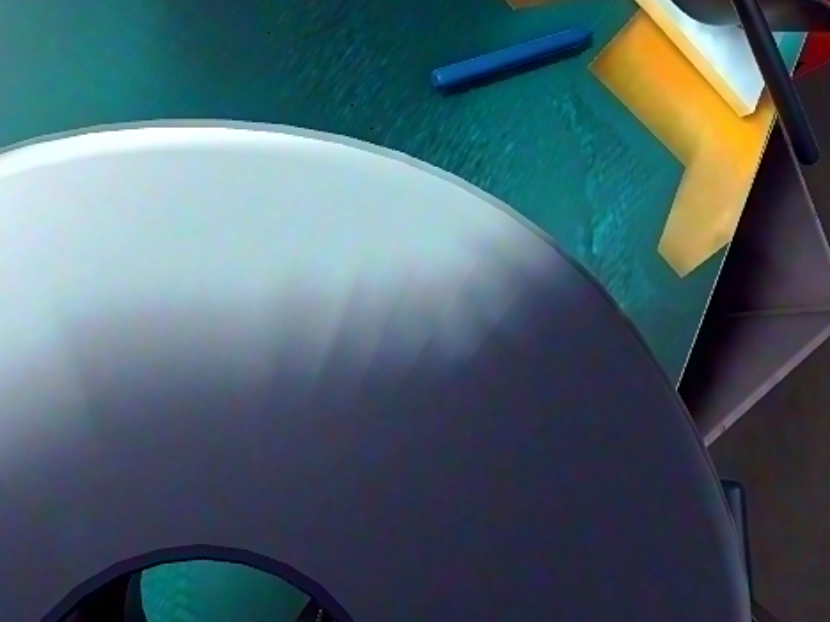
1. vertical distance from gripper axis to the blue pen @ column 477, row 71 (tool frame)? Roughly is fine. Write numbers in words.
Five centimetres up
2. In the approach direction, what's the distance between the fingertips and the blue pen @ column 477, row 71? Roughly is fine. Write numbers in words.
Twenty-eight centimetres
